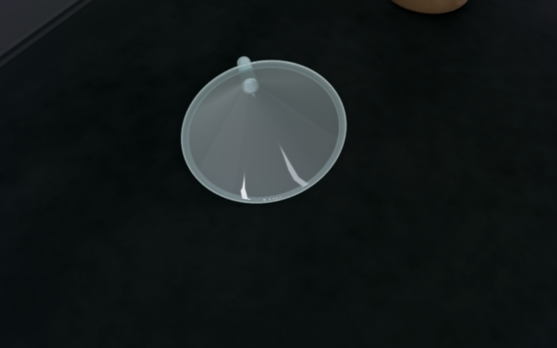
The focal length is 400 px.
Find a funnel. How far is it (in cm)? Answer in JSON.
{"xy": [278, 106], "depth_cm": 26.4}
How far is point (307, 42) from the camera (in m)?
0.326
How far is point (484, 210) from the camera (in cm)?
24.8
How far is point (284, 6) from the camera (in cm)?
34.9
